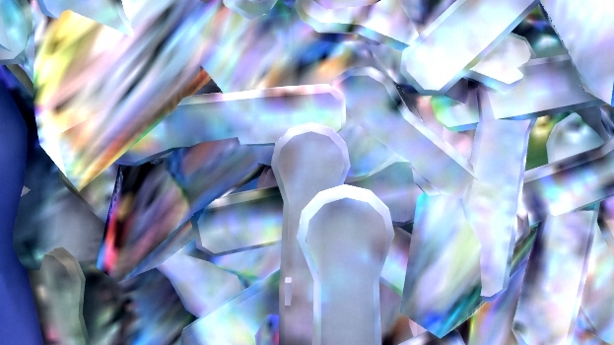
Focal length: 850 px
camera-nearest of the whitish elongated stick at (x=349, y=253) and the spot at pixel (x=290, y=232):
the whitish elongated stick at (x=349, y=253)
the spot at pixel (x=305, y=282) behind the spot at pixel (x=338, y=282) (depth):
3 centimetres
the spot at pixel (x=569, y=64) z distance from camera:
13 centimetres
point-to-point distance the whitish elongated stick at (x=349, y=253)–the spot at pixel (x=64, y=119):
5 centimetres
